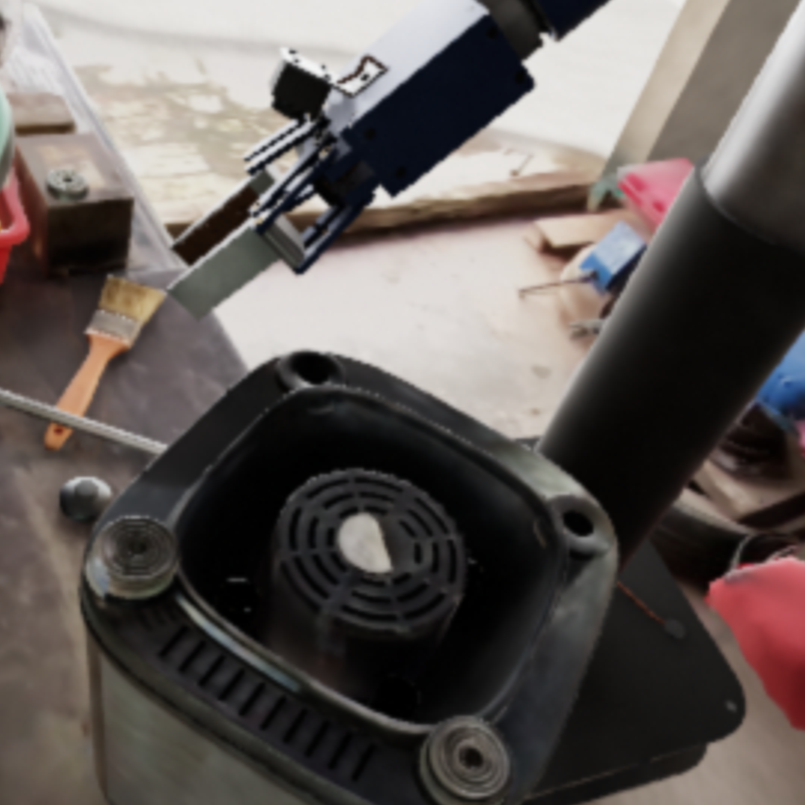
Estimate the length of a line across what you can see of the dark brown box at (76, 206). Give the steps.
Real span ~ 12.6 cm
Edge pixels: (66, 134), (86, 273)
Span in pixels = sqrt((86 - 66)**2 + (273 - 134)**2) = 140 px
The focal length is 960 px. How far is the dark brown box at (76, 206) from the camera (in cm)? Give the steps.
Distance from the camera = focal length * real span / span in pixels = 960 * 12.6 / 140 = 86.4 cm
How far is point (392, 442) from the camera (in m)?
0.503
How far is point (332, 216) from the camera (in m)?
0.455
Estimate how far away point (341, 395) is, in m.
0.492
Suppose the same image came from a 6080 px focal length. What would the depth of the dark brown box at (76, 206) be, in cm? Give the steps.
Distance from the camera = focal length * real span / span in pixels = 6080 * 12.6 / 140 = 547.2 cm
